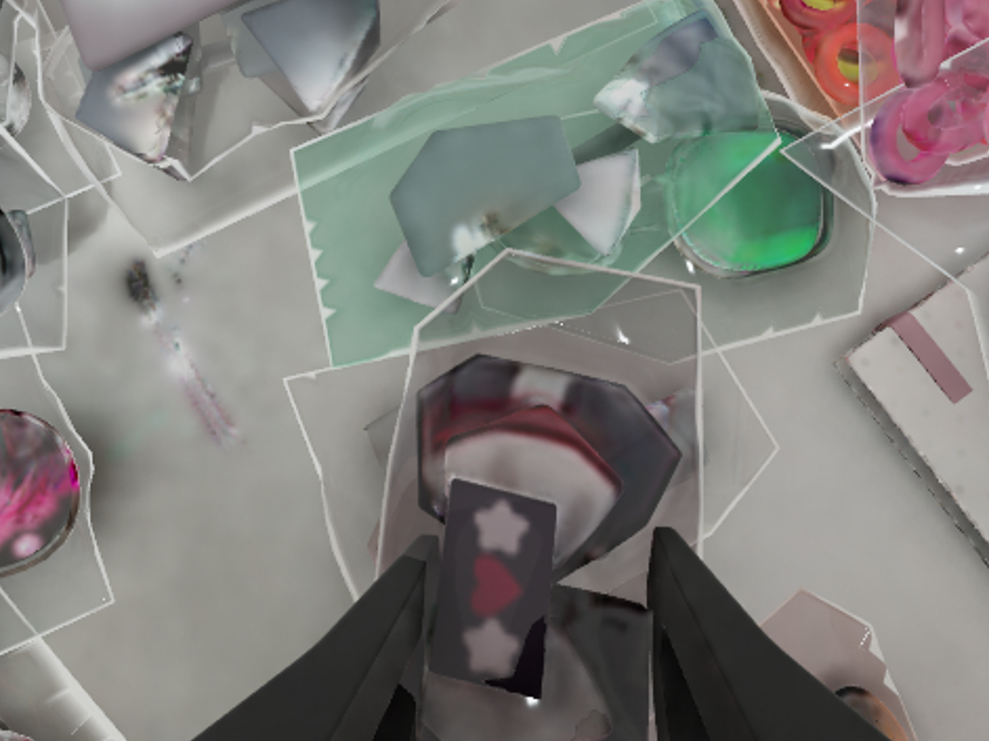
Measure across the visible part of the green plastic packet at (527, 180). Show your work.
Real size ≈ 12.0 cm
Edges: (313, 268), (757, 87)
Size in pixels = √((757 - 313)² + (268 - 87)²) = 479 px
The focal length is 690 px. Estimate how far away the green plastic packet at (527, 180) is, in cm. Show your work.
Depth = focal length · real size / size in pixels = 690 · 12.0 / 479 = 17.3 cm
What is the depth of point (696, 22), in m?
0.181
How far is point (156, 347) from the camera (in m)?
0.197
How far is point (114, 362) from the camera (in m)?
0.196
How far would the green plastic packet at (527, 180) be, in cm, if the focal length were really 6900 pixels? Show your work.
Depth = focal length · real size / size in pixels = 6900 · 12.0 / 479 = 172.9 cm
